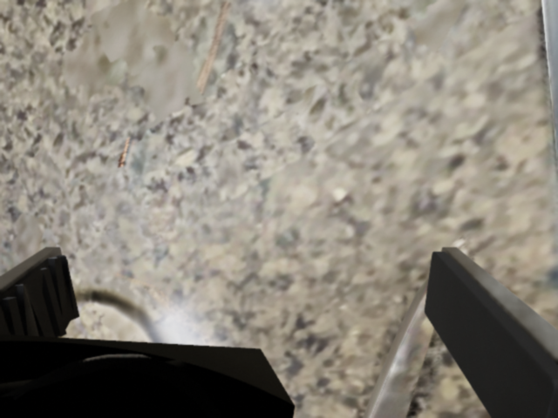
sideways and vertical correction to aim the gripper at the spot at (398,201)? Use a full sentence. Lining up the fingers on the spot at (398,201) means moving them 6.0 centimeters to the right and 0.2 centimeters up.
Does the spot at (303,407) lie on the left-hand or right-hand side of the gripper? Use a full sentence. Relative to the end effector, the spot at (303,407) falls on the right.
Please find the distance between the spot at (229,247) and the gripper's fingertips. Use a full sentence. From the fingertips, the distance to the spot at (229,247) comes to 8.7 centimeters.
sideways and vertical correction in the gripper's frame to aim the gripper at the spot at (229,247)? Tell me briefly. Move 1.7 centimeters to the left and 2.6 centimeters down.
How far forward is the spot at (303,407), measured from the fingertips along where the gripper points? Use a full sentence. Depth-wise, along the approach, the spot at (303,407) lies in front of the fingers by 5.8 centimeters.
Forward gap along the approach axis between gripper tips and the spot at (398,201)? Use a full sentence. Moving straight along its axis, the tool tip reaches the level of the spot at (398,201) after 6.7 centimeters.
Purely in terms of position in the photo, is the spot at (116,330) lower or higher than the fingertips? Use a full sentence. The spot at (116,330) is lower in the photo.
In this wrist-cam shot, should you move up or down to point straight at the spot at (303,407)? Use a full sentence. In my own camera frame, to point at the spot at (303,407) I have to go down.
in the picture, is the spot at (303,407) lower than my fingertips Yes.
